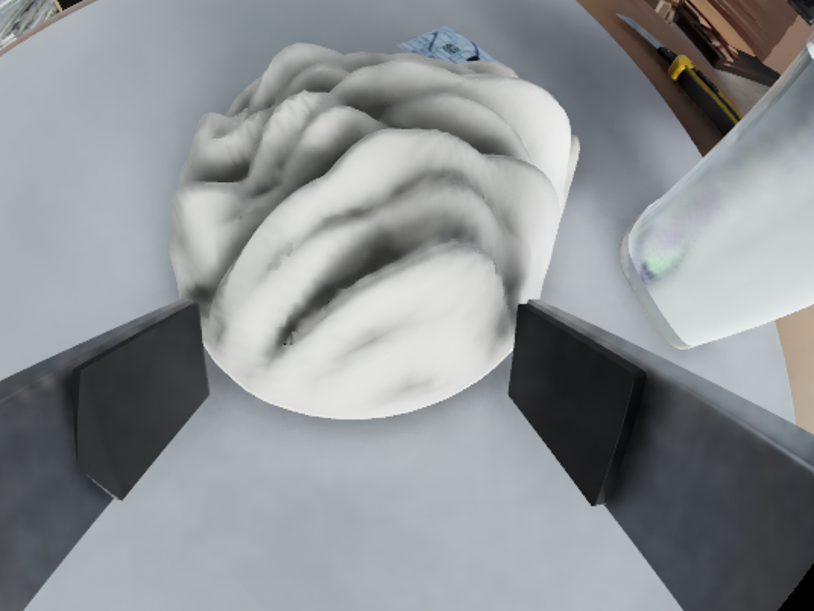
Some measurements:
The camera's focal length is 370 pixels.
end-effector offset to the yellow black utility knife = 27 centimeters to the right, 15 centimeters up, 12 centimeters forward
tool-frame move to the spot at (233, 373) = 4 centimeters to the left, 1 centimeter down, 1 centimeter forward
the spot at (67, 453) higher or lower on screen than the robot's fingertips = lower
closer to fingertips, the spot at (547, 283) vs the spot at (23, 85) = the spot at (547, 283)
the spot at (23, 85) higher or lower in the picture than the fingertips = higher
